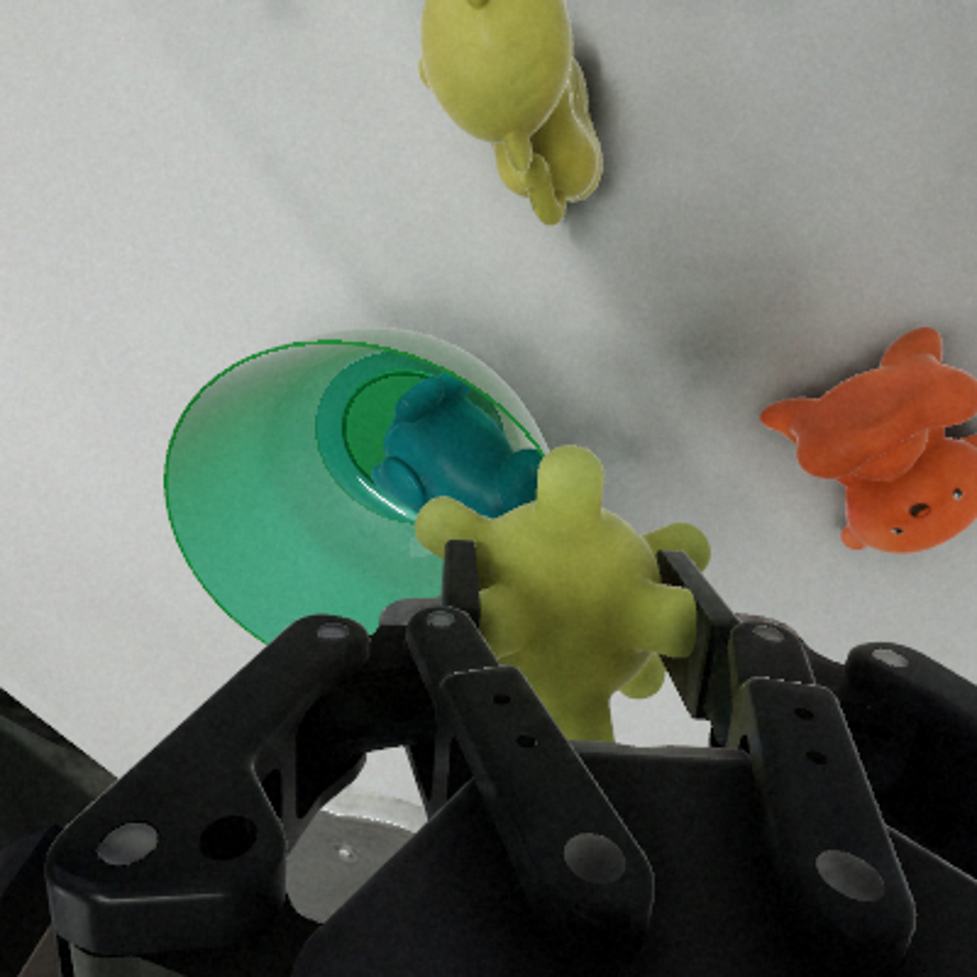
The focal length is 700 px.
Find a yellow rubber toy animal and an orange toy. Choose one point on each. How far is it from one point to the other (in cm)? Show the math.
Yellow rubber toy animal: pixel (499, 86), depth ≈ 17.5 cm
Orange toy: pixel (875, 450), depth ≈ 23.8 cm
Difference across the image ≈ 15.9 cm
Depth difference = 23.8 - 17.5 = 6.3 cm
Straight-line distance = √(difference across the image² + depth difference²) = √(15.9² + 6.3²) = 17.1 cm
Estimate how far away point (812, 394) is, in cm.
28.0
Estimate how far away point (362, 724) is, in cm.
11.6
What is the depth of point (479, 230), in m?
0.27
